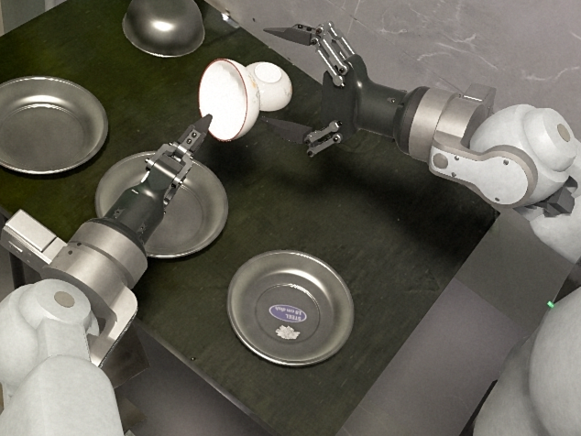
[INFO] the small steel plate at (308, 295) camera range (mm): 1009
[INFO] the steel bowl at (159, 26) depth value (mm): 1164
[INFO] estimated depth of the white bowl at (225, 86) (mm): 871
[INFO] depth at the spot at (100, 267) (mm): 724
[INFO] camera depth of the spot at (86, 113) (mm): 1090
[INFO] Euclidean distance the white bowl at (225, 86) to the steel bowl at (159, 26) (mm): 345
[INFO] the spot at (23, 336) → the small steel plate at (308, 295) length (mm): 417
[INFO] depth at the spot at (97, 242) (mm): 731
